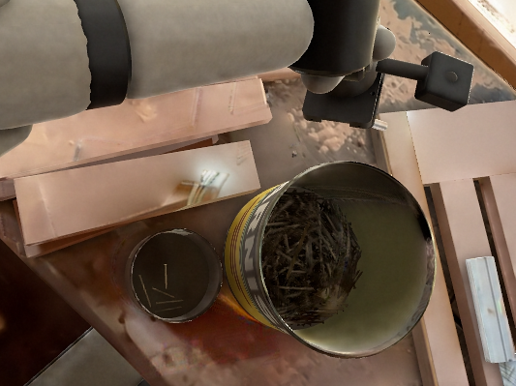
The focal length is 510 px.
the wooden board at (48, 193) real width: 64 millimetres.
the wooden board at (48, 193) longest visible dimension: 247 millimetres.
the wooden board at (48, 193) observed depth: 526 millimetres.
